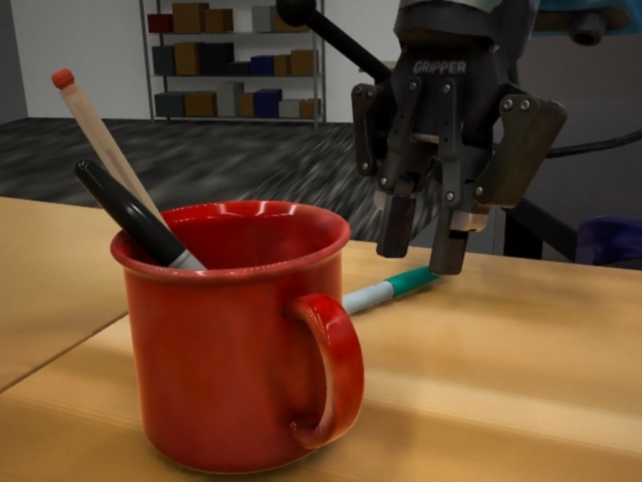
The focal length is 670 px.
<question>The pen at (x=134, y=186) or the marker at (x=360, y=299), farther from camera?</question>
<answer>marker</answer>
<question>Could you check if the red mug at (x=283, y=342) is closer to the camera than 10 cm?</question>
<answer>no</answer>
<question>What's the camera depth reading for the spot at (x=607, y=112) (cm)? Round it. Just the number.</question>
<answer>136</answer>
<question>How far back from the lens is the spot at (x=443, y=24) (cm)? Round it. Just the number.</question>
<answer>34</answer>
